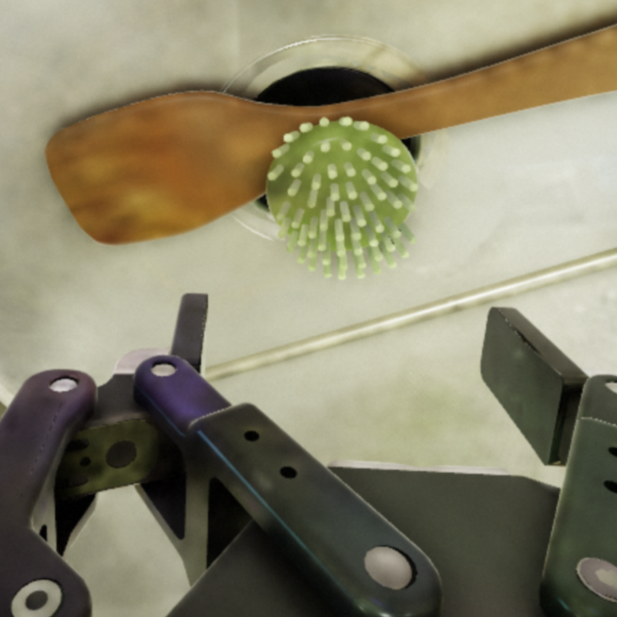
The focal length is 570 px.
The green scrub brush at pixel (344, 197) from point (591, 299), distance? A rough figure will do.
Answer: 14 cm
How far off is point (285, 95) from whoever took this picture? A rough figure will do.
Answer: 26 cm
the depth at point (568, 30)? A rough figure will do.
Answer: 23 cm
the depth at the green scrub brush at pixel (344, 197)? A rough figure will do.
Answer: 26 cm
I'm trying to figure out if point (116, 245) or point (137, 40) is closer to the camera. Which?
Answer: Point (137, 40)
What's the straight distance from point (285, 95) over to point (116, 245)? A rough figure will do.
Answer: 12 cm
